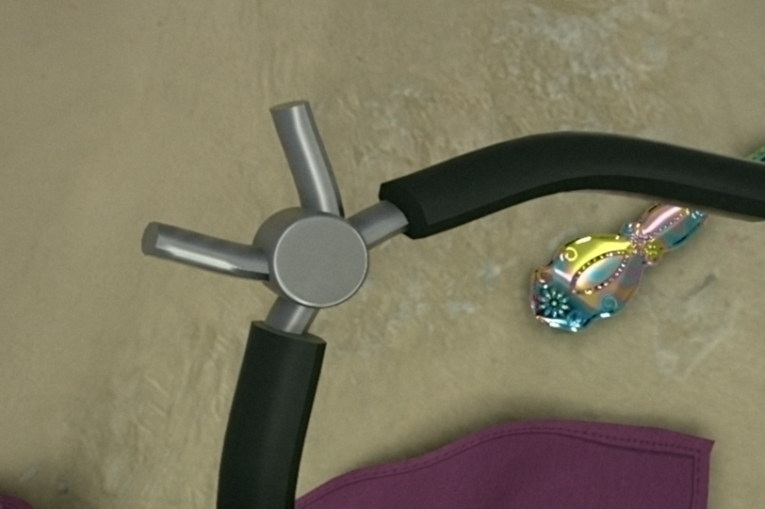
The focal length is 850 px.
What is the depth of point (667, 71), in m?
0.272
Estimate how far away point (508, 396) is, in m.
0.259
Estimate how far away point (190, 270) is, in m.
0.276
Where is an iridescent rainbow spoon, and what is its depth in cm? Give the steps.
Position in the image: (595, 278)
Opposite edges: (531, 308), (705, 221)
Apparent span = √((705 - 531)² + (308 - 221)²) = 195 px
True span ≈ 5.8 cm
Distance from the camera = focal length · true span / apparent span = 850 · 5.8 / 195 = 25.3 cm
